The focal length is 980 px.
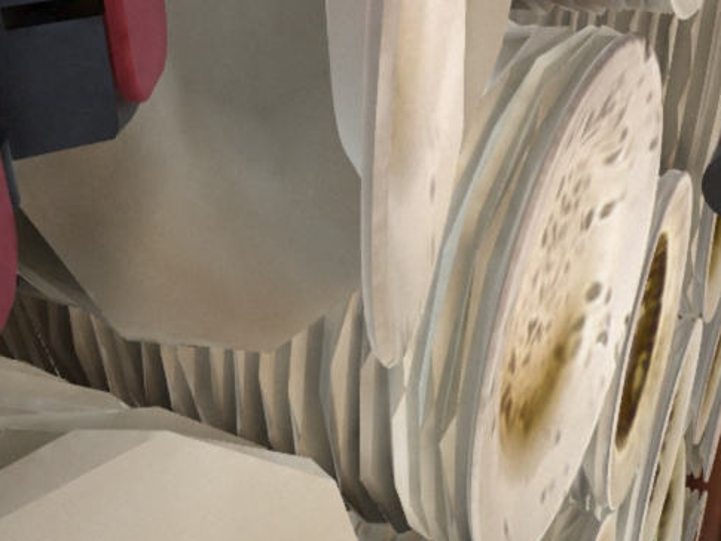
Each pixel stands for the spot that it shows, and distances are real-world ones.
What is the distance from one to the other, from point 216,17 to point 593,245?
0.30 meters

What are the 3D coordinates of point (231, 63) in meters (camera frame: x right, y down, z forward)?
(-0.032, -0.051, 0.244)

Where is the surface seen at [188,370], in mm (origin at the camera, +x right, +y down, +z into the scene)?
(-69, 40, 395)

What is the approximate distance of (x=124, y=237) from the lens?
199 millimetres

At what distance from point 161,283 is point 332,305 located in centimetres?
7.5

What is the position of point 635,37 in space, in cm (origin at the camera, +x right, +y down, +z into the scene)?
(11.1, -9.4, 39.1)

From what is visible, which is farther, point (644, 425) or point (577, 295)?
point (644, 425)

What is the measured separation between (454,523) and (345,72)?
22.9cm

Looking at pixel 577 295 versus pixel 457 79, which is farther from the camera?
pixel 577 295

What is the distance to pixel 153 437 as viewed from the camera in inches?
5.45

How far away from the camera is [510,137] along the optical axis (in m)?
0.34

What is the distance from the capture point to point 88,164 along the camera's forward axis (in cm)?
18.5

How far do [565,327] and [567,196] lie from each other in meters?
0.08

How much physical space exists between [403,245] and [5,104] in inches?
4.88

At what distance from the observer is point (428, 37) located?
292 mm

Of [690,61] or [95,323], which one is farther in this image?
[690,61]

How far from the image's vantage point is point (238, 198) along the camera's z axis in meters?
0.24

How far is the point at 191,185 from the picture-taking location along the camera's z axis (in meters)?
0.22

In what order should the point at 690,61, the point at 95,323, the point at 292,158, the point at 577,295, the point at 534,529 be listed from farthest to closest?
1. the point at 690,61
2. the point at 577,295
3. the point at 534,529
4. the point at 95,323
5. the point at 292,158

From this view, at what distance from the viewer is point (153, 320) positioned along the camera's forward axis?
0.21 meters

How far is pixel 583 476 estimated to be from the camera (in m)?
0.65

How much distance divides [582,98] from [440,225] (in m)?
0.08

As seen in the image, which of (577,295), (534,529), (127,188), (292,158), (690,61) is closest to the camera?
(127,188)
